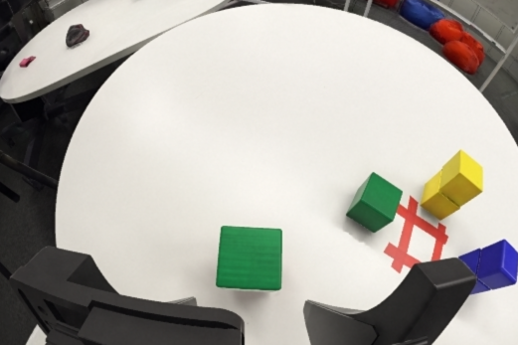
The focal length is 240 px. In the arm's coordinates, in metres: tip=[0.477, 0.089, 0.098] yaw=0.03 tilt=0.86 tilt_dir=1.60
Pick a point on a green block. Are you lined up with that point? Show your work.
Green block: pixel (237, 270)
Where the gripper would land, going straight down: (250, 303)
Offset right in the image ≈ -0.010 m
Offset up in the image ≈ 0.025 m
Image right, in the arm's axes = (cos(yaw), sin(yaw)) = (cos(0.03), sin(0.03)) = (1.000, 0.030)
Image up, in the arm's axes = (-sin(yaw), cos(yaw)) = (-0.030, 1.000)
Move = offset right × image right + offset up × image up = -0.010 × (1.000, 0.030) + 0.025 × (-0.030, 1.000) = (-0.011, 0.025) m
Target = tip + move = (0.477, 0.089) + (-0.011, 0.025) = (0.466, 0.114) m
Length of the move = √((-0.011)² + 0.025²) = 0.027 m
Lined up (within 0.02 m)? 0.027 ≥ 0.02, so no
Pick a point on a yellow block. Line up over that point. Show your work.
Yellow block: pixel (458, 173)
Where the gripper would land, going straight down: (250, 303)
Offset right in the image ≈ 0.262 m
Offset up in the image ≈ 0.128 m
Image right, in the arm's axes = (cos(yaw), sin(yaw)) = (cos(0.03), sin(0.03)) = (1.000, 0.030)
Image up, in the arm's axes = (-sin(yaw), cos(yaw)) = (-0.030, 1.000)
Move = offset right × image right + offset up × image up = 0.262 × (1.000, 0.030) + 0.128 × (-0.030, 1.000) = (0.258, 0.136) m
Target = tip + move = (0.477, 0.089) + (0.258, 0.136) = (0.735, 0.225) m
Length of the move = √(0.258² + 0.136²) = 0.292 m
Lined up already (within 0.02 m)? 0.292 ≥ 0.02, so no
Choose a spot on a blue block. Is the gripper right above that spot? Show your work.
Blue block: pixel (505, 266)
Where the gripper would land, going straight down: (250, 303)
Offset right in the image ≈ 0.314 m
Offset up in the image ≈ -0.002 m
Image right, in the arm's axes = (cos(yaw), sin(yaw)) = (cos(0.03), sin(0.03)) = (1.000, 0.030)
Image up, in the arm's axes = (-sin(yaw), cos(yaw)) = (-0.030, 1.000)
Move = offset right × image right + offset up × image up = 0.314 × (1.000, 0.030) + (-0.002) × (-0.030, 1.000) = (0.314, 0.007) m
Target = tip + move = (0.477, 0.089) + (0.314, 0.007) = (0.791, 0.096) m
Length of the move = √(0.314² + 0.007²) = 0.314 m
Lined up (within 0.02 m)? 0.314 ≥ 0.02, so no
